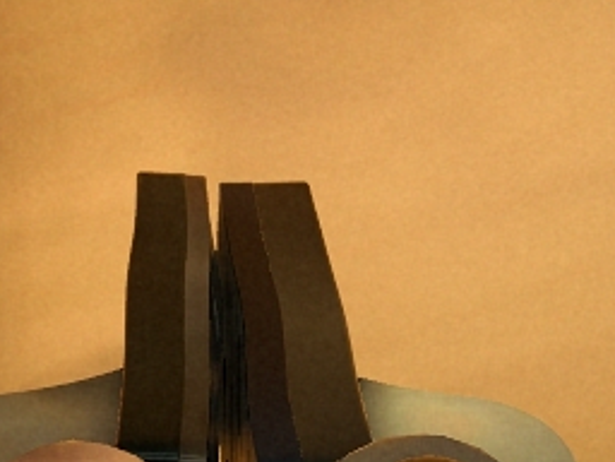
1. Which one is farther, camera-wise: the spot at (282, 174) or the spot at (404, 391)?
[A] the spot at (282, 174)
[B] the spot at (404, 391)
[A] the spot at (282, 174)
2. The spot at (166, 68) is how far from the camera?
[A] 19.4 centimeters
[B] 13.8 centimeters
[A] 19.4 centimeters
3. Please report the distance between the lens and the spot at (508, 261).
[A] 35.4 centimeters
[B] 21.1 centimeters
[B] 21.1 centimeters
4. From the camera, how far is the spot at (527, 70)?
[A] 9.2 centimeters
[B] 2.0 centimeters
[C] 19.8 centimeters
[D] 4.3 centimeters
[C] 19.8 centimeters
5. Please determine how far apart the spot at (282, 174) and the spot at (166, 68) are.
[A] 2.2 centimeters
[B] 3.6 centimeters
[A] 2.2 centimeters
